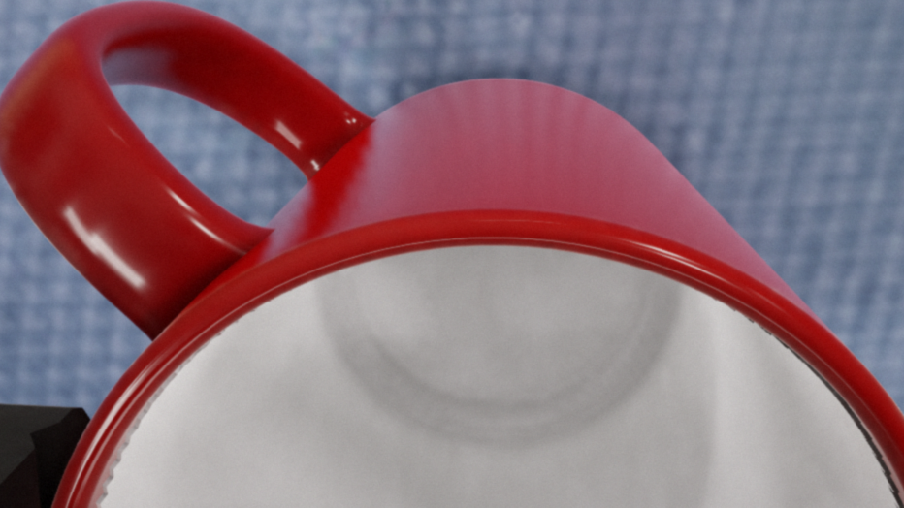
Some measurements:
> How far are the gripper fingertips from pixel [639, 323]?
The distance from the fingertips to pixel [639, 323] is 2.8 in.
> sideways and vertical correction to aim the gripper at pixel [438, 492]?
Depth aside, aligning with pixel [438, 492] needs a move of 0.3 in left and 1.2 in down.
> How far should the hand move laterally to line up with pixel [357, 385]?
The arm's lateral step to align the jaws with pixel [357, 385] is 0.9 in left.
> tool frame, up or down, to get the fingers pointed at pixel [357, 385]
In the tool frame, pointing straight at pixel [357, 385] requires the gripper to move down.
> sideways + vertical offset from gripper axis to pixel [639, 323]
To line the gripper up with pixel [639, 323] in its own frame, it should move 0.9 in right and 0.4 in down.
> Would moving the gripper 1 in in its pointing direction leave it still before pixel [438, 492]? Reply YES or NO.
YES
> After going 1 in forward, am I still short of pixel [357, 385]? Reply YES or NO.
YES
